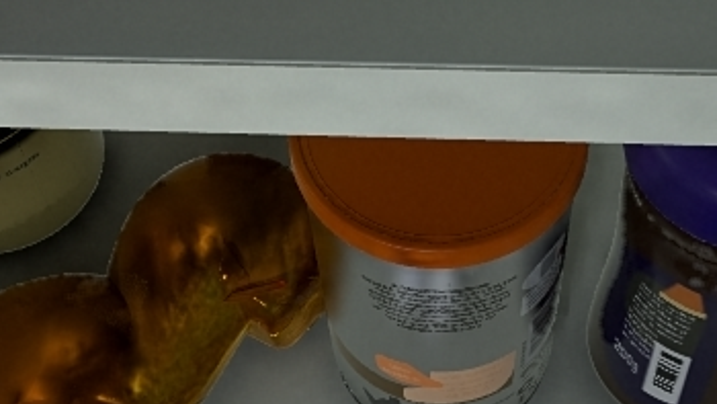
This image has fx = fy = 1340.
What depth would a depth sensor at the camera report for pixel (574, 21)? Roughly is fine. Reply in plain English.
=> The z-distance from the camera to pixel (574, 21) is 19 cm.
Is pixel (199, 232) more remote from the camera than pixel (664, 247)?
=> Yep
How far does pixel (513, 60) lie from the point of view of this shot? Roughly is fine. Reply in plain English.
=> In this image, the depth of pixel (513, 60) is roughly 19 cm.
